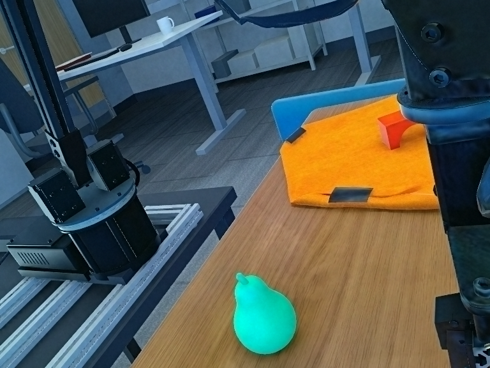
the green pear depth value ... 27.0 centimetres
the green pear grip opening ... 4.0 centimetres
